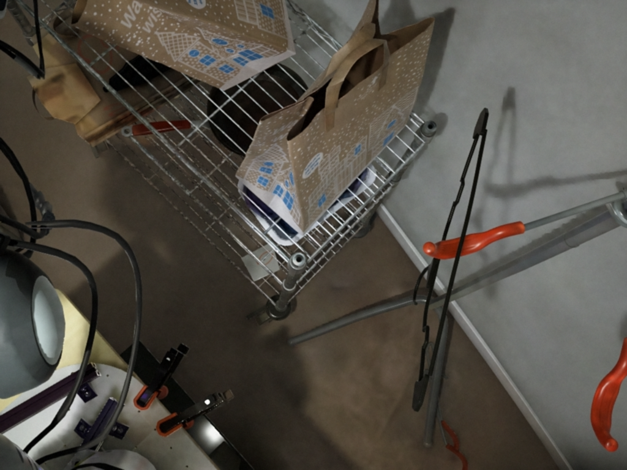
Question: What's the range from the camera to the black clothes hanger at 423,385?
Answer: Its depth is about 71.5cm.

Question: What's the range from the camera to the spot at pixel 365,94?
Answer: Its depth is about 95.9cm.

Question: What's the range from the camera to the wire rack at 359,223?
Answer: Its depth is about 200.5cm.

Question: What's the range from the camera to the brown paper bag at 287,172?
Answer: Its depth is about 112.3cm.

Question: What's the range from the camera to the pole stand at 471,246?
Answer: Its depth is about 77.5cm.

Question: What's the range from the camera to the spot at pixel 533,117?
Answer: Its depth is about 118.6cm.

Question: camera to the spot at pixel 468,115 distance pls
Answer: About 137.9cm from the camera.

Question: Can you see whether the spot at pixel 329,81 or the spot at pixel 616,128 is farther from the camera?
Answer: The spot at pixel 329,81, I'd say.

